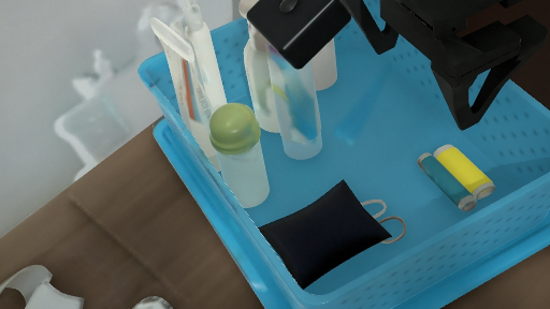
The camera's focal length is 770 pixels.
Can you tell if the teal thread spool at <464, 199> is closer to the camera than the spot at <532, 50>? True or false?
Answer:
False
Distance, the dark pincushion at <317, 250> to the container at <234, 124>? (in cm) Tell me briefly.
Answer:
Close to 10.9 cm.
How distant is the teal thread spool at <464, 199> from the translucent squeeze tube at <287, 86>? (in cm) Tell me briefly.
Answer:
That's roughly 16.1 cm.
Would you say the container at <234, 124> lies more than 30 cm from where the camera is? True or false?
Answer:
True
Find the depth of the dark pincushion at <317, 250>. (in cm) Tell me briefly.
Answer:
I'd say 55.6 cm.
Depth of the spot at <479, 103> from the viewer? (in cm) Tell me briefly.
Answer:
The depth is 46.8 cm.
How far is it from the spot at <356, 300> over to the yellow thread spool at <451, 159>? (in cm) Tell me briefly.
Answer:
Close to 17.3 cm.
Is the translucent squeeze tube at <287, 86> less than 30 cm from the camera? True or false?
Answer:
False
